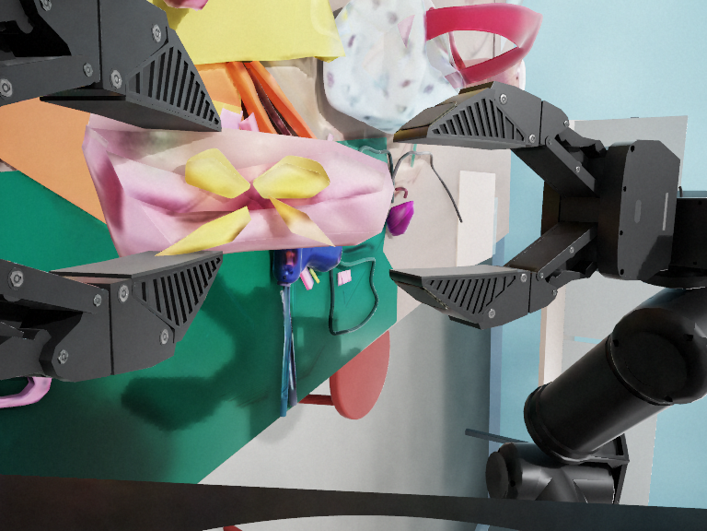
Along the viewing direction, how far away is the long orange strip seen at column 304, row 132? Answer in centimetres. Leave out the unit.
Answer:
55.6
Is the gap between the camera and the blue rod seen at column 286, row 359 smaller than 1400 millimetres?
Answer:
Yes.
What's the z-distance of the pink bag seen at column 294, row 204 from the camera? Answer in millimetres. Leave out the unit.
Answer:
213
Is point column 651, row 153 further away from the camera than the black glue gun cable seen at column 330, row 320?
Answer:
No.
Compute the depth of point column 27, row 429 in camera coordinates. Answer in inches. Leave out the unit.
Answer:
13.2
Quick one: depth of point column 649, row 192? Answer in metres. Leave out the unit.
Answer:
0.305
